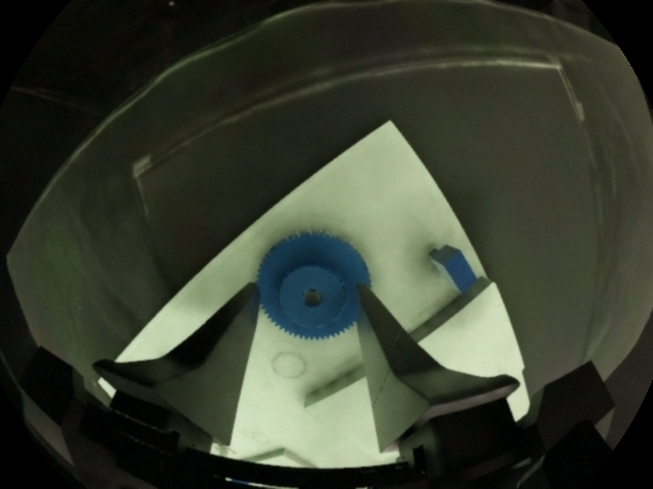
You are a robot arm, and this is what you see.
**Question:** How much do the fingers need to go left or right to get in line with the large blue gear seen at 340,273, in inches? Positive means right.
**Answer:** 0.6

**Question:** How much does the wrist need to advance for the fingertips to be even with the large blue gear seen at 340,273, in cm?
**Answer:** 1.3

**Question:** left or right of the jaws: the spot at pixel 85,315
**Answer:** left

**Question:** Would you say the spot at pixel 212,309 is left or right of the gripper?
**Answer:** left

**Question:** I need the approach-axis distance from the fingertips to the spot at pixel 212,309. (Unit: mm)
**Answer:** 12

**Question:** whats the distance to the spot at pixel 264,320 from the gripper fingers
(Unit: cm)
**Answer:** 4.6

